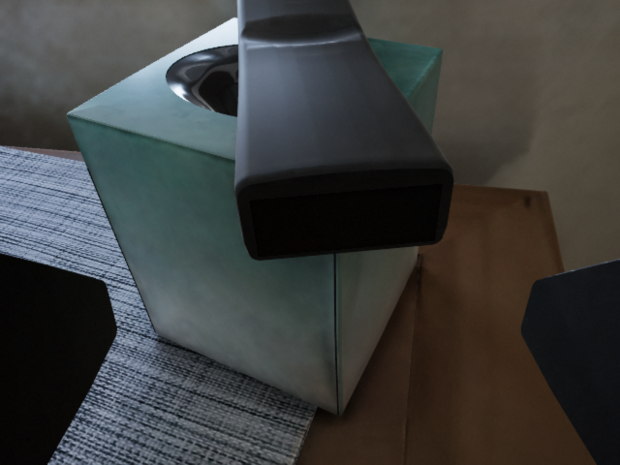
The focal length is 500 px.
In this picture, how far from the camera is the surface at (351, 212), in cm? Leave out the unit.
11
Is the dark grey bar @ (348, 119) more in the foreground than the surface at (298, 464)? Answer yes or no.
yes
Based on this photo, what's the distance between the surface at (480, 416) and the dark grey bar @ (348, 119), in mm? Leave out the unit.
167
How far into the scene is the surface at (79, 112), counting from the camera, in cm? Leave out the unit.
18
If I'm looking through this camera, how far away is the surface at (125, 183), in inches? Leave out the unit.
8
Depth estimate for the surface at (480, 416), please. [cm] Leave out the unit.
22
